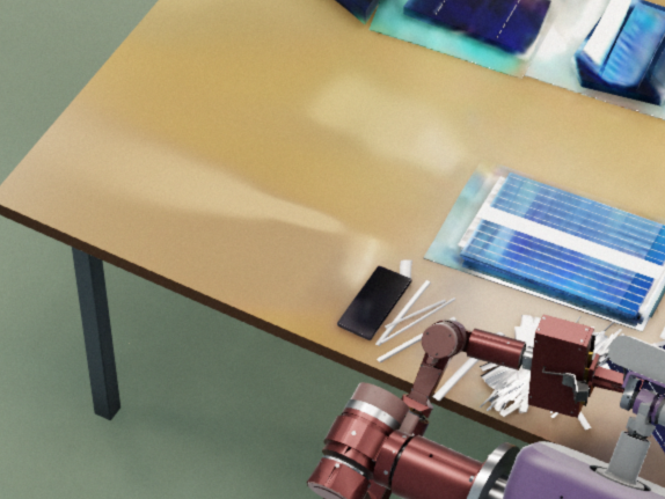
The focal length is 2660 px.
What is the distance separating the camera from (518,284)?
14.829ft

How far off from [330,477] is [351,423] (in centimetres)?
8.5

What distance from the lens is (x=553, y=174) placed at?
15.398ft

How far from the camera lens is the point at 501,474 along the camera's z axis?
12.381 ft

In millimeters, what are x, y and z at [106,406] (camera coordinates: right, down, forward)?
(-449, 312, 5250)

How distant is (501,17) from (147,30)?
656 millimetres

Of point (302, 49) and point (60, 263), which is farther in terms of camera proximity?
point (60, 263)

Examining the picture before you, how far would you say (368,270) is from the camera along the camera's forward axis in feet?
14.939

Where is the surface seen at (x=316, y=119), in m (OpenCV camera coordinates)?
(-0.028, -0.234, 4.791)

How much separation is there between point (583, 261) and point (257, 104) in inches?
27.25

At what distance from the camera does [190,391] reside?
5325 millimetres

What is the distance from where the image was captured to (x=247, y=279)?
454.4 cm

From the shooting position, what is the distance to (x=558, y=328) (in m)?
4.091

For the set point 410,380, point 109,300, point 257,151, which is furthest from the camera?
point 109,300

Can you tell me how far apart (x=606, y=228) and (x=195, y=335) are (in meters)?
1.150

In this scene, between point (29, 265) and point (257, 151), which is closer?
point (257, 151)

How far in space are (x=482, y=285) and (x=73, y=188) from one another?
2.464 ft

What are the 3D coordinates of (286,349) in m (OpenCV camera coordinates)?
(-0.093, 0.202, 5.394)

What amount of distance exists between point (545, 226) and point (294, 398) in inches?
36.11

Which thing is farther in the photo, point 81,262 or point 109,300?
point 109,300

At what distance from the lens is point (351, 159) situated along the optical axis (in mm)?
4726

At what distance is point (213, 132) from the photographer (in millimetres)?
4775

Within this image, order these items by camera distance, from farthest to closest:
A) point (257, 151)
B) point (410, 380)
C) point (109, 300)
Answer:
point (109, 300) > point (257, 151) > point (410, 380)
